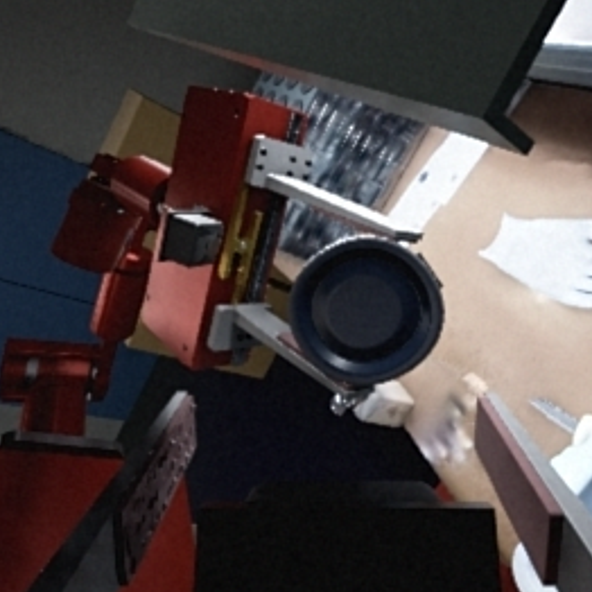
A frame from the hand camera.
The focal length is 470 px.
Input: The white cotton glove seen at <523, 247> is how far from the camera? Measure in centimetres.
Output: 61.1 cm.
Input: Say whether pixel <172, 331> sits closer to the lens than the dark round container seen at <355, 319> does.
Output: Nope.
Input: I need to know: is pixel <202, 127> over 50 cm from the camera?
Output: Nope.
